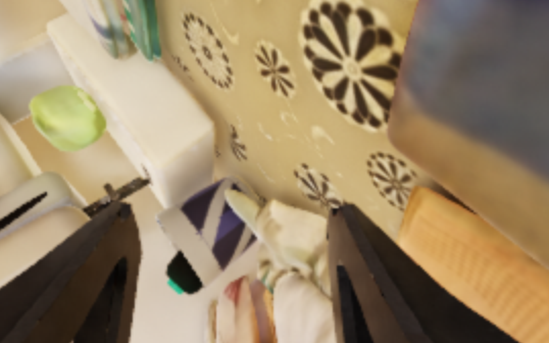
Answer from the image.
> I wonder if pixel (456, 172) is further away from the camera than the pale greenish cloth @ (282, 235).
nope
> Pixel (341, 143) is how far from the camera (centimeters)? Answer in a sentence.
Measured from the camera, pixel (341, 143) is 24.2 centimeters away.
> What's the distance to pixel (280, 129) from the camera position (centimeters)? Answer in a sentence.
Pixel (280, 129) appears at a camera distance of 29.8 centimeters.
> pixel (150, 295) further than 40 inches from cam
nope
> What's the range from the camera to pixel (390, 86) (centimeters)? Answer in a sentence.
Pixel (390, 86) lies at roughly 18.3 centimeters from the camera.
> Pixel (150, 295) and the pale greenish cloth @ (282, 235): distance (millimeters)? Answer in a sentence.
The segment joining pixel (150, 295) and the pale greenish cloth @ (282, 235) has a length of 234 millimeters.
